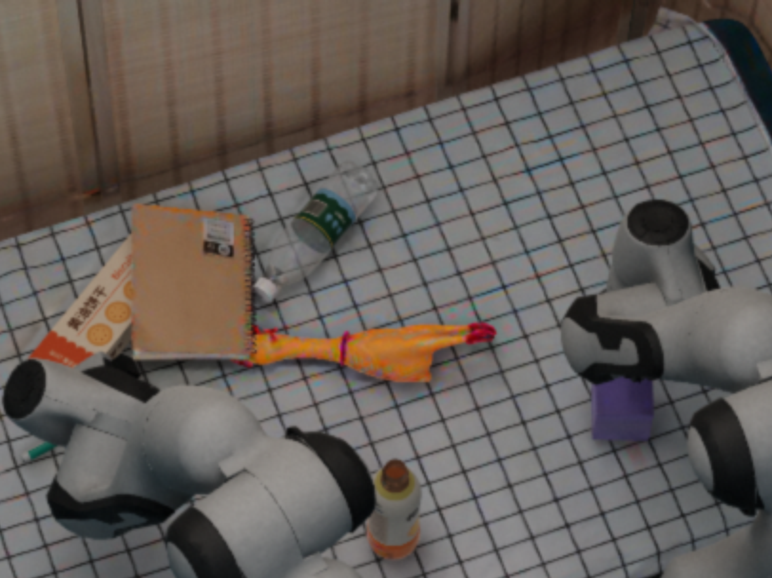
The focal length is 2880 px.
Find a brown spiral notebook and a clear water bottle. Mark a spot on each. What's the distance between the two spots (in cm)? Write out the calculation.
Brown spiral notebook: pixel (208, 257), depth ≈ 366.7 cm
Clear water bottle: pixel (341, 215), depth ≈ 369.8 cm
Offset across the image ≈ 17.7 cm
Depth offset = 369.8 - 366.7 = 3.1 cm
Straight-line distance = sqrt(offset across the image^2 + depth offset^2) = sqrt(17.7^2 + 3.1^2) = 18.0 cm
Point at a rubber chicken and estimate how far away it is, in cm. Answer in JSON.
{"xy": [409, 356], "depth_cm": 360.3}
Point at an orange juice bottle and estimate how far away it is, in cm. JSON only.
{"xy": [388, 512], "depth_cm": 340.5}
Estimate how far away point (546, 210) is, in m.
3.774
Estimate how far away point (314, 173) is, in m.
3.788
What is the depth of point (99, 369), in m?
3.186
